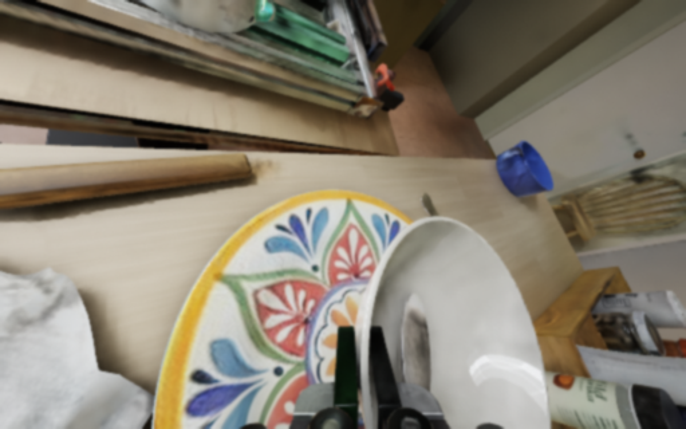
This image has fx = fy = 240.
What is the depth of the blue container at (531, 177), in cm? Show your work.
Actual size ≈ 10.1 cm
Opposite edges: (509, 148), (536, 194)
Apparent size = sqrt((536 - 509)^2 + (194 - 148)^2) = 53 px
Depth = focal length * actual size / apparent size = 240 * 10.1 / 53 = 45.7 cm
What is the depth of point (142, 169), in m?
0.150
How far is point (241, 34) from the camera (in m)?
0.267
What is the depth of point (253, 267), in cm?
16.1
